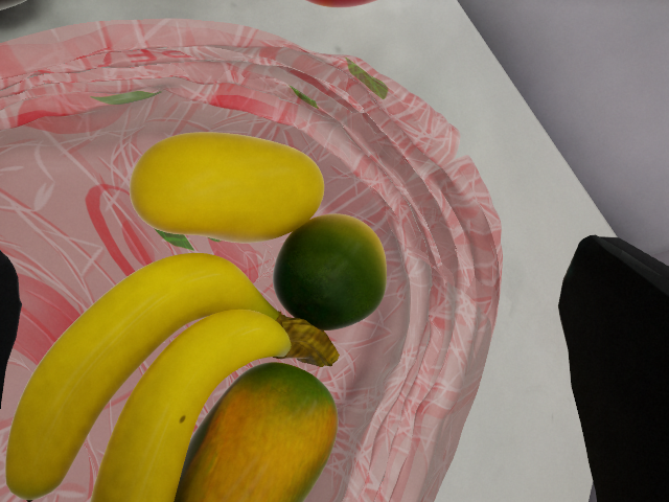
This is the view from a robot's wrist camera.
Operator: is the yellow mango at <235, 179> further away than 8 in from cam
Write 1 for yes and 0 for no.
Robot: 1
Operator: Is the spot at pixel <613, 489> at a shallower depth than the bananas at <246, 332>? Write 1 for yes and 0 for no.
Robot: 1
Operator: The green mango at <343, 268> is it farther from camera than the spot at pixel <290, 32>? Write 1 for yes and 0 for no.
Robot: 0
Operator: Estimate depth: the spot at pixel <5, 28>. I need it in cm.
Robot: 30.3 cm
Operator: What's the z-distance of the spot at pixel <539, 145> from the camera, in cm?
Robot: 66.4 cm
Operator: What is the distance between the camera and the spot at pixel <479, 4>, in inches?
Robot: 27.7 in
